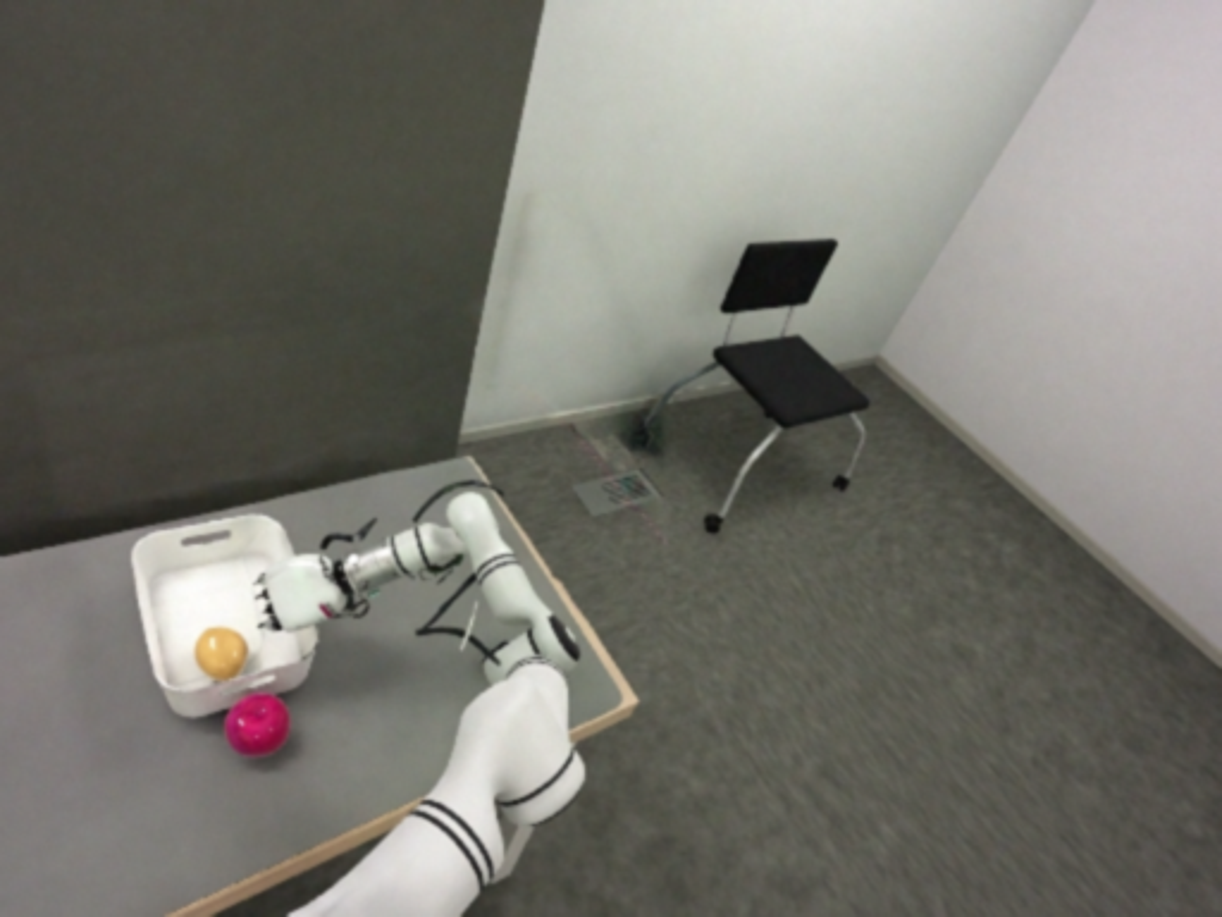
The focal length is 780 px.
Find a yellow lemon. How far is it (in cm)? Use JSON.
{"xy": [218, 650], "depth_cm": 107.9}
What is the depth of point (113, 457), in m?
1.37
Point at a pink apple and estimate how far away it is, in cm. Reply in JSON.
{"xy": [244, 722], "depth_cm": 101.4}
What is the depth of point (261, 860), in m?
0.97
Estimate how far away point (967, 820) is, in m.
2.21
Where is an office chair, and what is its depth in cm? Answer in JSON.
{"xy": [762, 368], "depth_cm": 274.4}
